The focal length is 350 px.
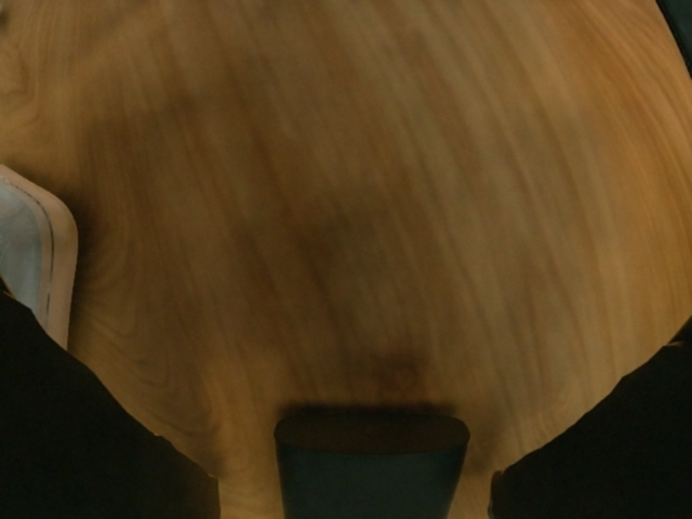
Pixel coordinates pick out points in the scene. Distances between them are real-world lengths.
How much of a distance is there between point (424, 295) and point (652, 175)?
6.8cm

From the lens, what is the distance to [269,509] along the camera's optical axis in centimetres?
7.8

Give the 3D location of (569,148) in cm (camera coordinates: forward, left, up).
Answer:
(6.2, -4.8, 2.4)

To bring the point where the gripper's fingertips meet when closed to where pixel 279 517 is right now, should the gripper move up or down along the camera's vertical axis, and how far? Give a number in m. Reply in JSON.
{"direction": "down", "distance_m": 0.026}

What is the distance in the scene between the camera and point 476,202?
6.4cm

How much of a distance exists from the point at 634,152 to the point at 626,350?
0.051 meters

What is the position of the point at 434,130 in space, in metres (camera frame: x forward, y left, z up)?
(0.062, -0.017, 0.024)

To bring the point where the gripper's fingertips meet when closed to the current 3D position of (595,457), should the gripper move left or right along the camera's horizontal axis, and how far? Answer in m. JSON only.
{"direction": "right", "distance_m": 0.031}

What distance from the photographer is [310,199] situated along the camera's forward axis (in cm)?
6.4

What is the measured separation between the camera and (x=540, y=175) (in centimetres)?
6.3

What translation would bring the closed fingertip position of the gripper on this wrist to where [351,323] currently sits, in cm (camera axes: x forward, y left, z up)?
(0.3, 0.2, 3.4)

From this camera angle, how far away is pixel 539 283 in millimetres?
67

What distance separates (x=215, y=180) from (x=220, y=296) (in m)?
0.023

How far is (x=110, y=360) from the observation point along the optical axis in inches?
2.76

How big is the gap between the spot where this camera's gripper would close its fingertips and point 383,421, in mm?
14

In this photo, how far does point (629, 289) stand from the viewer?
2.64 inches

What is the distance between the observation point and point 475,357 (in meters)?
0.070

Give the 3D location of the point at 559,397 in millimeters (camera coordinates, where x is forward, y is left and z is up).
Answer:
(72, -54, -35)

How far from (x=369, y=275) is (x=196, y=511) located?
0.194 feet

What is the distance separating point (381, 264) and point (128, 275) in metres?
0.054

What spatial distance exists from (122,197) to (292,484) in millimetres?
70

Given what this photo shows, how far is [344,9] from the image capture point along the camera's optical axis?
0.187ft
